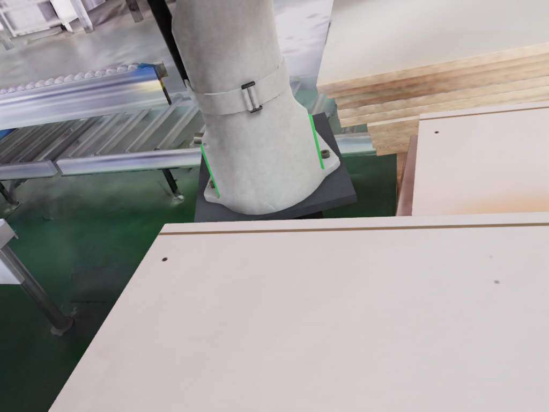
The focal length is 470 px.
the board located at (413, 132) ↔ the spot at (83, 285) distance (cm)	173.0
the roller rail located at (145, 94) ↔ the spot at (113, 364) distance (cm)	108.7
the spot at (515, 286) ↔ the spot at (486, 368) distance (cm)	8.4
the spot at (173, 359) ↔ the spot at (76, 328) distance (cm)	173.8
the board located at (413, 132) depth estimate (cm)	93.8
